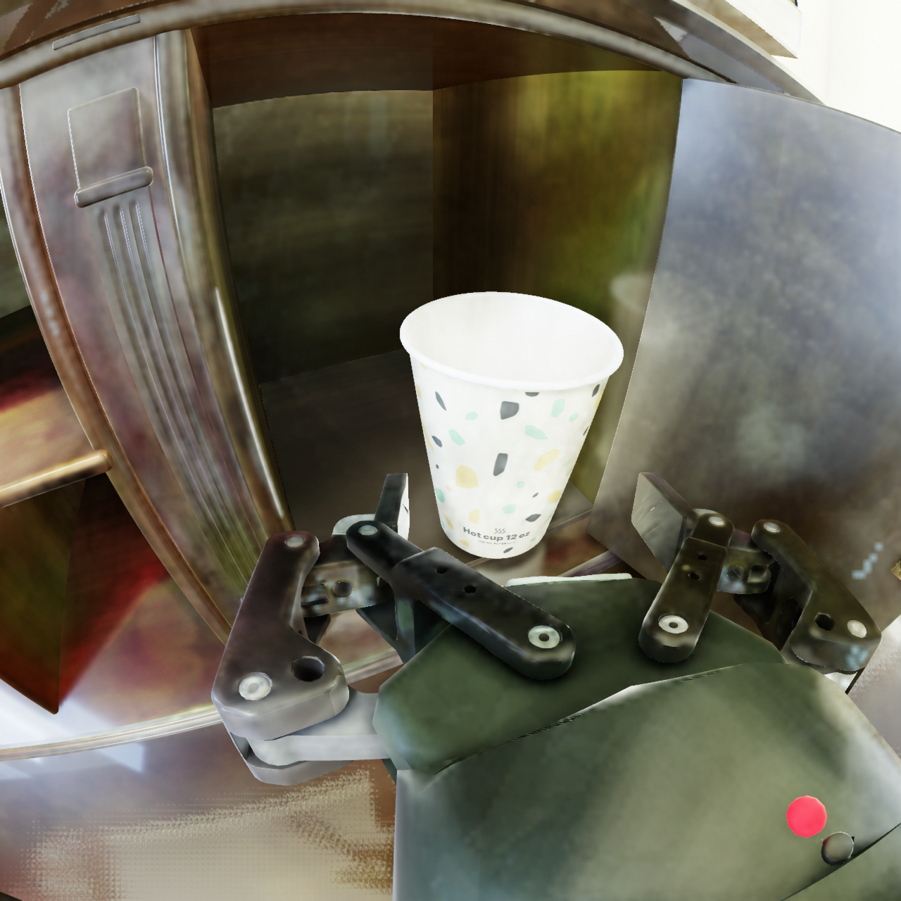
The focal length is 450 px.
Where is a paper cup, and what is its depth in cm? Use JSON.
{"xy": [477, 364], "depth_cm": 22.7}
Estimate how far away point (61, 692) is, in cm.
14.7
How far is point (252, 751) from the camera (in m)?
0.068
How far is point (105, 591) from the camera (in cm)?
19.9
